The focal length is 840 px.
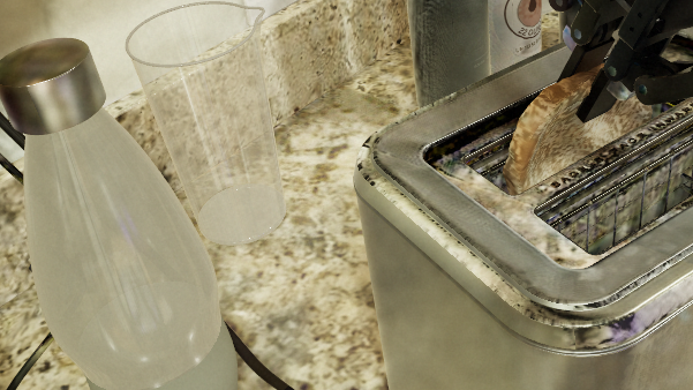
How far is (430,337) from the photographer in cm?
42.1

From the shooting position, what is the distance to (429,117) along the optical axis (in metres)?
0.445

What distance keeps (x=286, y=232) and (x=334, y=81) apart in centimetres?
21.8

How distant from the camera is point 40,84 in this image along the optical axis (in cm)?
37.2

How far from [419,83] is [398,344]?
1.189 ft

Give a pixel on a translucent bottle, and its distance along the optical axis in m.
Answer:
[157,301], 0.438 m

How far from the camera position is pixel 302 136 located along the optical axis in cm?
80.0

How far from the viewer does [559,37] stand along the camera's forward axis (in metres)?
0.845

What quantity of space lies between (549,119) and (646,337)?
12.3cm

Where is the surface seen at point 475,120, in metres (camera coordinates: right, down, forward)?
(0.069, -0.040, 0.443)

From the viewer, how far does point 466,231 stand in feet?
1.221

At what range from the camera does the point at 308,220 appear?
70.4cm

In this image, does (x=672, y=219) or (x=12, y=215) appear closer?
(x=672, y=219)

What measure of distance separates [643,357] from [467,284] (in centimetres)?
7.7

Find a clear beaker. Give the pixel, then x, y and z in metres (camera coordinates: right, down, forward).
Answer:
(226, 121), at (-0.087, -0.053, 0.610)

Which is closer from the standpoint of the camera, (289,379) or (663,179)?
(663,179)

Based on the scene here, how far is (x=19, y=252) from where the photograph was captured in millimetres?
665

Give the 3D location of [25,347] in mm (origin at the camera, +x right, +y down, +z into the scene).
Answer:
(-236, 112, 638)

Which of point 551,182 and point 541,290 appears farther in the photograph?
point 551,182

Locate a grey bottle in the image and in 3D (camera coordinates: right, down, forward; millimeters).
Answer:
[460, 54], at (101, -124, 734)
